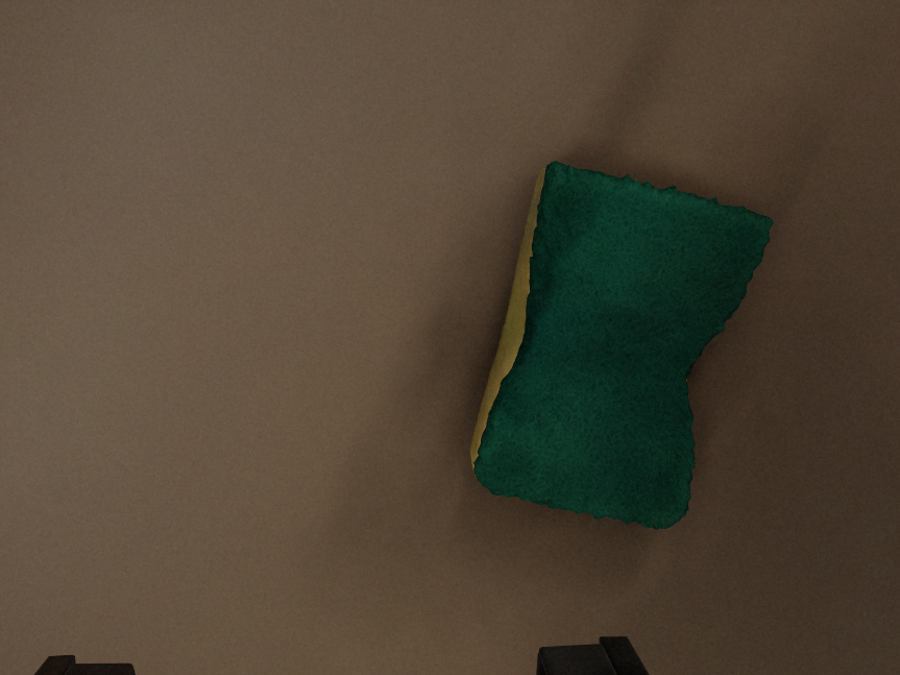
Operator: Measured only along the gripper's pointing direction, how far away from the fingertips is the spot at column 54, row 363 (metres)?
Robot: approximately 0.143 m
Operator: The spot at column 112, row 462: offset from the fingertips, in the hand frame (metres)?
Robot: 0.083 m to the left; 0.003 m up; 0.144 m forward
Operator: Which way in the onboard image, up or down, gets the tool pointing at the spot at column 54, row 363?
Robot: up
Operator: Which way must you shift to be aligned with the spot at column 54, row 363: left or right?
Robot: left
